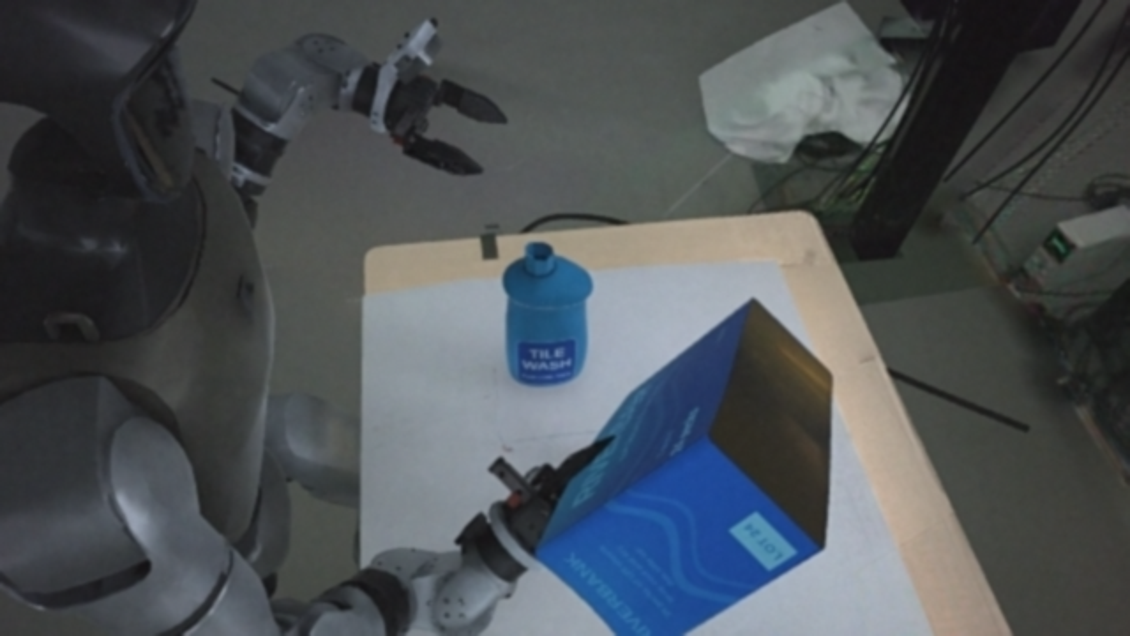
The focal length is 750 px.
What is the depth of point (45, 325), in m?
0.369
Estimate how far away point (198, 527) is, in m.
0.393
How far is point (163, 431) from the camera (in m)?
0.388
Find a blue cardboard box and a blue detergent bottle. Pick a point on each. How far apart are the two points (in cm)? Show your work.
Blue cardboard box: at (640, 523), depth: about 48.0 cm
Blue detergent bottle: at (537, 304), depth: about 68.5 cm
Difference in the image plane: about 16.1 cm
Depth difference = 68.5 - 48.0 = 20.5 cm
Total distance = sqrt(difference in the image plane^2 + depth difference^2) = sqrt(16.1^2 + 20.5^2) = 26.1 cm
